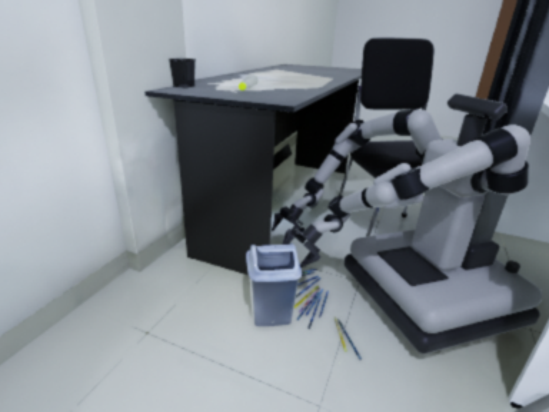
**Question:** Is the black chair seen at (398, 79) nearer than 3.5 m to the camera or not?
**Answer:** yes

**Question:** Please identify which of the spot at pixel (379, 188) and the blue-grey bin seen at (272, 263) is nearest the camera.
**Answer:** the spot at pixel (379, 188)

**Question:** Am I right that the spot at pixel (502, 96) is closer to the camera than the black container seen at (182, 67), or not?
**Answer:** yes

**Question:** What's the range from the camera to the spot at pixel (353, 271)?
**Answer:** 1.40 m

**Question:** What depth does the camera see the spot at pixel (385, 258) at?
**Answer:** 1.28 m

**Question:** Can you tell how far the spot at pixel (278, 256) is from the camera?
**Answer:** 1.21 m

